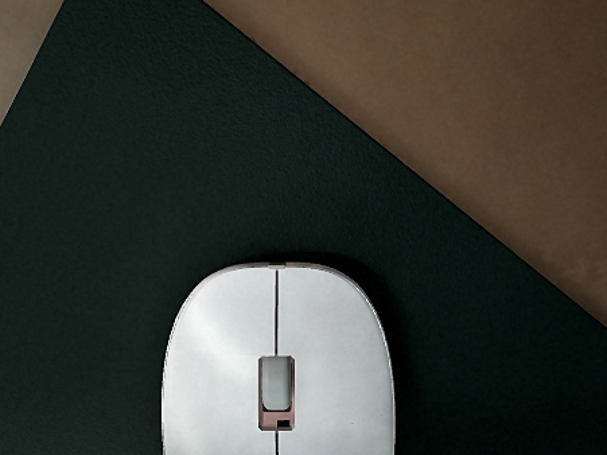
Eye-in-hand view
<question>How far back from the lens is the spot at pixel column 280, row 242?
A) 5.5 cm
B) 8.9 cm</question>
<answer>B</answer>
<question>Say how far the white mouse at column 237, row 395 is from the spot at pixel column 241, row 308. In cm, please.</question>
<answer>2.0 cm.</answer>
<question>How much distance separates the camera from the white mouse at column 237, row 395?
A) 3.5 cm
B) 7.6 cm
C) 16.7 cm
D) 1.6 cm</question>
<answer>B</answer>
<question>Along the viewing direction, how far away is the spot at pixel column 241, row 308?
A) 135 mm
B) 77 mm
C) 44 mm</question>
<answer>B</answer>
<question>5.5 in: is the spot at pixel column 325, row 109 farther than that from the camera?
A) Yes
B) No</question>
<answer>B</answer>
